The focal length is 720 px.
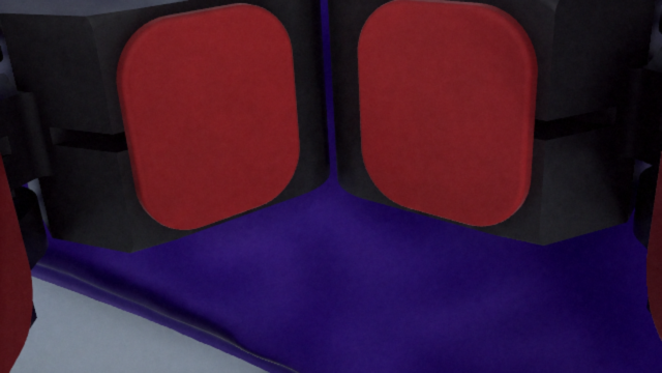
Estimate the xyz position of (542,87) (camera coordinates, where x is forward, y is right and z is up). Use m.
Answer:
(0.101, 0.030, 0.014)

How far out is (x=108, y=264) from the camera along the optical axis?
182mm

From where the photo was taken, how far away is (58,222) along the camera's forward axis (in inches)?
4.74

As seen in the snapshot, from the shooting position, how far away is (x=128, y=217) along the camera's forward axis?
0.113 m

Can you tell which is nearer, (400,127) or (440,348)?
(400,127)

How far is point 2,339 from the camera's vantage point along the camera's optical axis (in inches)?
3.34

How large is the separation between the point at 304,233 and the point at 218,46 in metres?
0.076

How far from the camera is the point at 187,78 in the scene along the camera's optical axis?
0.109 m

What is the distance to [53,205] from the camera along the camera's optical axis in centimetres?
11.9

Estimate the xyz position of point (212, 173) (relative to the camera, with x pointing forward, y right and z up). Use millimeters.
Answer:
(117, -19, 2)

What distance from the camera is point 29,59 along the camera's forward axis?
0.356ft

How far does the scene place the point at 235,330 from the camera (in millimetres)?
181

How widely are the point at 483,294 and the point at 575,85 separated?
81mm

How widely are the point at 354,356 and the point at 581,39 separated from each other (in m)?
0.102

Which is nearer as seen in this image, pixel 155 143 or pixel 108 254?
pixel 155 143

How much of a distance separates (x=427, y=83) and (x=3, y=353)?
0.068 meters

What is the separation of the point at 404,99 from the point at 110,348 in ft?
0.424

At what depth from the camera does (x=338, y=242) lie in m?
0.177

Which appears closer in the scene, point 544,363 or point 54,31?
point 54,31

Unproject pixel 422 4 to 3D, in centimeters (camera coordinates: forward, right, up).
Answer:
(10.6, 1.3, 2.7)
